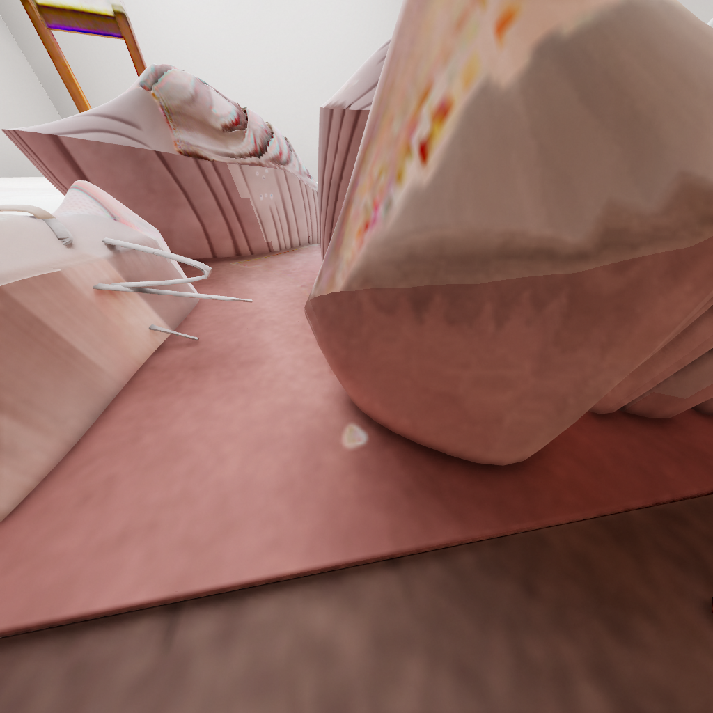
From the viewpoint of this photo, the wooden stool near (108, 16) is 0.602 metres away.
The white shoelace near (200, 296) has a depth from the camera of 0.161 metres.
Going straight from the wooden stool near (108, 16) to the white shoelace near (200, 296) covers 1.175 metres.
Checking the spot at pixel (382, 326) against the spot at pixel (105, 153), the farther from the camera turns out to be the spot at pixel (105, 153).
